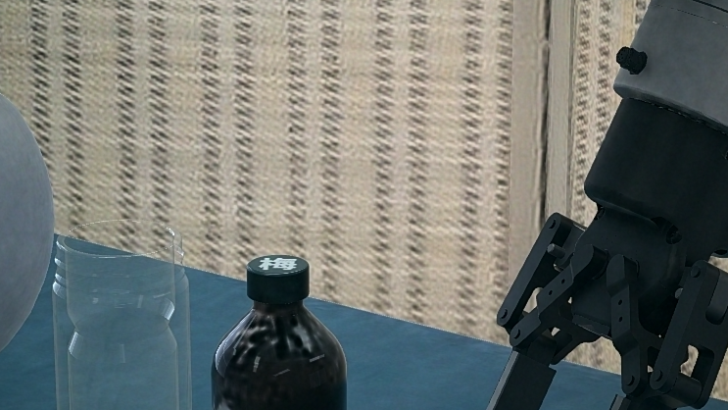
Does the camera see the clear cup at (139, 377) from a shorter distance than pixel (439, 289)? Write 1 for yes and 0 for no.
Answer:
1
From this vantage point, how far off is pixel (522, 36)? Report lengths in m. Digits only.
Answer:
1.98
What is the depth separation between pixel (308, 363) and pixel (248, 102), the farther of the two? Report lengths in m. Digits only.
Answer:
0.73
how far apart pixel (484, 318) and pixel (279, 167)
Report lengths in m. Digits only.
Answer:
0.18
